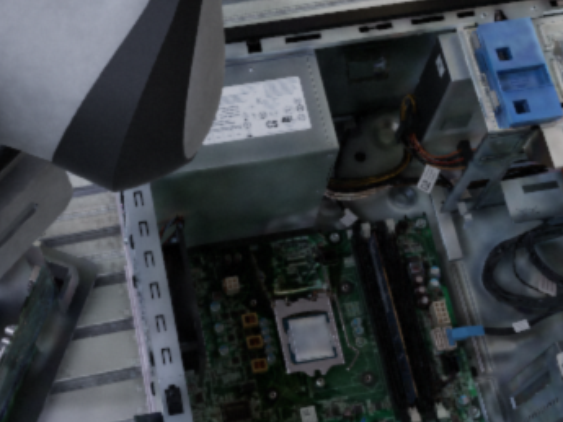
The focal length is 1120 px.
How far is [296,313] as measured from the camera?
894 millimetres

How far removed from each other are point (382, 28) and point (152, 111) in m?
0.404

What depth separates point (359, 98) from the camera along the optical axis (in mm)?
953

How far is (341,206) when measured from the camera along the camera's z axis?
93.5cm

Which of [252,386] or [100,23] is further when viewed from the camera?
[252,386]

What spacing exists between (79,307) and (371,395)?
239mm

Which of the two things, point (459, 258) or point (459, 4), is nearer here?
point (459, 4)

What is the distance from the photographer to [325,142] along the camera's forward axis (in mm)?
794

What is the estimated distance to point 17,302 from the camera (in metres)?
0.881

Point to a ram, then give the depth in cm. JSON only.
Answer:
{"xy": [382, 279], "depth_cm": 88.5}

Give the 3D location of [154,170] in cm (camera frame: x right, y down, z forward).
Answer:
(-5.5, -1.8, 48.3)

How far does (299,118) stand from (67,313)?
249 mm

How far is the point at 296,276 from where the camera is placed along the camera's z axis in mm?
906

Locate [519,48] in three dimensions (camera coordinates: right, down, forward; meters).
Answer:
(0.171, -0.118, 0.825)

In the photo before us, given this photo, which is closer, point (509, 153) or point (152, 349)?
point (152, 349)

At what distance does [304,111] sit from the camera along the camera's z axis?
80.1 cm

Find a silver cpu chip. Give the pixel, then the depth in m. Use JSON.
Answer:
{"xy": [305, 331], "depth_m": 0.881}

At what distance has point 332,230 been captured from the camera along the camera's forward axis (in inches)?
36.79

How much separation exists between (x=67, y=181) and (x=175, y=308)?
14.5cm
